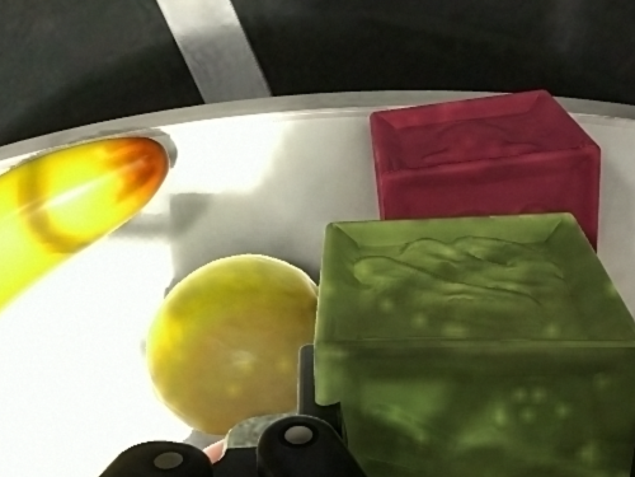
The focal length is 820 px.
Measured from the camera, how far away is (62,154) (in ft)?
0.764

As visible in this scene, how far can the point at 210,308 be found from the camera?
232mm

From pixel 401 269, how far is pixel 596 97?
0.936 m

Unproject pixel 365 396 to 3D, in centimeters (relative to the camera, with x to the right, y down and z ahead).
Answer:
(0.8, 2.7, 13.9)

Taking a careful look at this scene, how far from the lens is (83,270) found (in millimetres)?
274

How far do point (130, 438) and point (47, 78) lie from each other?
0.783m

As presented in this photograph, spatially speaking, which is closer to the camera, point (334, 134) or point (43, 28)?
point (334, 134)

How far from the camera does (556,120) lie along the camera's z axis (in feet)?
0.736

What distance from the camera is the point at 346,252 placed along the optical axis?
0.167 metres

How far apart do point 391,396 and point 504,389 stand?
0.061 ft

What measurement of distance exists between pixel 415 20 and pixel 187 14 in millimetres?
270

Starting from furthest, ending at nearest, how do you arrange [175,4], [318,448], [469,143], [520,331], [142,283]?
1. [175,4]
2. [142,283]
3. [469,143]
4. [520,331]
5. [318,448]

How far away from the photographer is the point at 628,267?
10.87 inches

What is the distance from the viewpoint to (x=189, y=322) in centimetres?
23.3

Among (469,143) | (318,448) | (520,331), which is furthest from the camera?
(469,143)

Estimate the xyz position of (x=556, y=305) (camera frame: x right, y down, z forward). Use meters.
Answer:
(0.043, 0.012, 0.146)

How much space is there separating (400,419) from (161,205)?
14.6cm

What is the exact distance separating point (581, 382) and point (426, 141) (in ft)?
0.355

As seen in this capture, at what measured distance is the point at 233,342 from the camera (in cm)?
22.8

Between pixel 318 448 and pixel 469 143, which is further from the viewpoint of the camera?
pixel 469 143

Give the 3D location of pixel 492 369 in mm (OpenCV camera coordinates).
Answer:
(28, 21, 133)

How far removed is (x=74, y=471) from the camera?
31.2 centimetres
